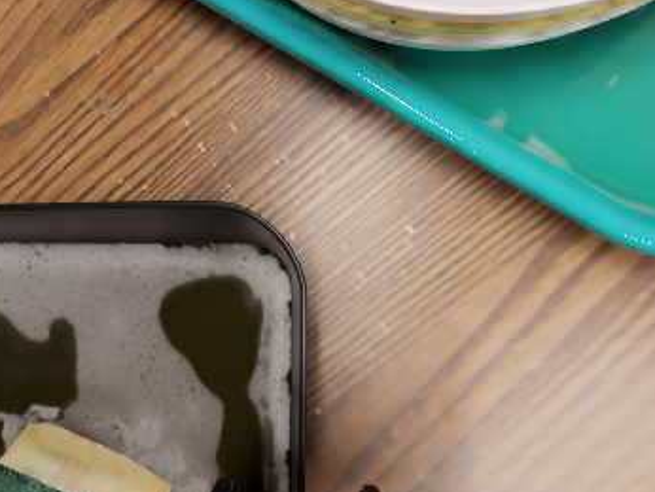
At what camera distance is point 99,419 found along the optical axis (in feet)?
0.47

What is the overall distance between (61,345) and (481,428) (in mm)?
147

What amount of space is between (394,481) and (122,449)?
9.5 centimetres

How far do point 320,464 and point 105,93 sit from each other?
151 mm

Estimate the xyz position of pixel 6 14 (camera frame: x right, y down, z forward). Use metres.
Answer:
(-0.117, -0.082, 0.162)

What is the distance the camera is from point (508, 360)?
5.76 inches

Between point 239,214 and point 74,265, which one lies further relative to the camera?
point 74,265

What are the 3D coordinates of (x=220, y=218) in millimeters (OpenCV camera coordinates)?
(-29, -6, 118)

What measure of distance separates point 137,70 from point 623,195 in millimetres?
163

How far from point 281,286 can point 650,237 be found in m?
0.10

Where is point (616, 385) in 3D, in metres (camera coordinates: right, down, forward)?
(0.091, 0.046, 0.145)

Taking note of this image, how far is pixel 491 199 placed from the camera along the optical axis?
0.15 meters

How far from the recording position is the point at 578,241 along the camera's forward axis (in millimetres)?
148

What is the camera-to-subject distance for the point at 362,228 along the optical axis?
0.15 meters

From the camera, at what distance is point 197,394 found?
0.467ft

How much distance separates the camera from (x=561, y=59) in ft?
0.49

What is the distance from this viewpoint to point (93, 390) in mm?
144

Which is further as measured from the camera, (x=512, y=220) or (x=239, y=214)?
(x=512, y=220)

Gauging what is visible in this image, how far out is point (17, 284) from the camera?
0.15 meters

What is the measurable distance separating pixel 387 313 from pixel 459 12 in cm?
8.5
